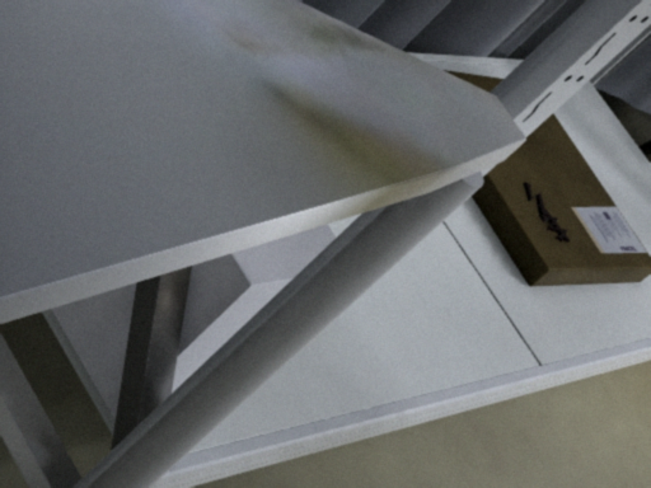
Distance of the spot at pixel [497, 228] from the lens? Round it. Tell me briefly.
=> About 7 feet from the camera.
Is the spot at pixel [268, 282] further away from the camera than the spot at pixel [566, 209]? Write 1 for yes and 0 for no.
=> 0
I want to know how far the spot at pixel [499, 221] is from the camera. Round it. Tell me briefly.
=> Around 7 feet.
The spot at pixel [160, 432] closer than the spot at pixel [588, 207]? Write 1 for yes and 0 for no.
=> 1
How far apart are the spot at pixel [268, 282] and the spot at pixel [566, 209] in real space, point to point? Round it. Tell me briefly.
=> About 3 feet apart.
